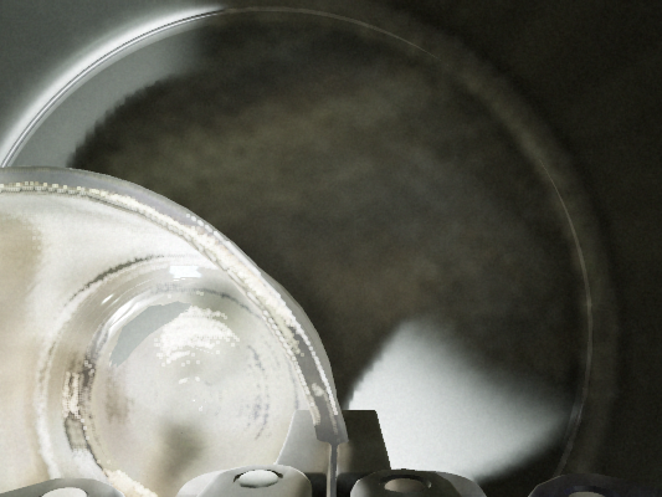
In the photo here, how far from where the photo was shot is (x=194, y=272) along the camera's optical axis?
0.551ft

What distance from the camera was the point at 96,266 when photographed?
157 mm

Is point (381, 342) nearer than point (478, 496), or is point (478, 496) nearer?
point (478, 496)

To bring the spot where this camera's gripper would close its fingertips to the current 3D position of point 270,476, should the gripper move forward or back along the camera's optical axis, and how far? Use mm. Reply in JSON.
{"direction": "back", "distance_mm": 44}

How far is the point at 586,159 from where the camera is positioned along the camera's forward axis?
0.15 metres

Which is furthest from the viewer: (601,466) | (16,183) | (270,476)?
(601,466)

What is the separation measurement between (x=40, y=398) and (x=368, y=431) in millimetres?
117

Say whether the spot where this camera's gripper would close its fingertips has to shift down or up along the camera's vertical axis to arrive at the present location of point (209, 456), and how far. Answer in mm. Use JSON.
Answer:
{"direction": "down", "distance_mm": 20}

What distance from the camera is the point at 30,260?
132 millimetres

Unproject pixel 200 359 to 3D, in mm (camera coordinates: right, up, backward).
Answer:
(-39, -33, -170)

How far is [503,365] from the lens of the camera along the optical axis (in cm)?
16.3

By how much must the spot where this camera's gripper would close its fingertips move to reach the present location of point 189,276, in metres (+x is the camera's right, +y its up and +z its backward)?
(-0.042, 0.033, -0.062)

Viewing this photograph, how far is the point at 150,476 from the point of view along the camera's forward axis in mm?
170

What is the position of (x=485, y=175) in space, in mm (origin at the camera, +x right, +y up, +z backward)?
(44, 21, -164)

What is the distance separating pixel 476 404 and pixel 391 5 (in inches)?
4.57

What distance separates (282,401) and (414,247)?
0.193ft

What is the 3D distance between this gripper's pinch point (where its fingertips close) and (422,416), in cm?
6.4

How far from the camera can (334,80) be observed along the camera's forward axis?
0.553ft

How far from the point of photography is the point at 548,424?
161 millimetres

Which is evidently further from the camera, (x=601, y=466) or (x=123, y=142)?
(x=123, y=142)

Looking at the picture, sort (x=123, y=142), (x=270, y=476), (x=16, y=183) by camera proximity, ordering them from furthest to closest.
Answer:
(x=123, y=142) > (x=16, y=183) > (x=270, y=476)

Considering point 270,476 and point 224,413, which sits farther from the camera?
point 224,413

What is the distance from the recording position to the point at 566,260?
0.531ft

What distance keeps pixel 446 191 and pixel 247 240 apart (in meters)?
0.06

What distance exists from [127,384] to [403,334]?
0.274 feet

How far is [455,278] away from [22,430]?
0.13 meters

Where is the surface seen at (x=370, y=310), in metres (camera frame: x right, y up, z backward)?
(0.012, -0.018, -0.166)
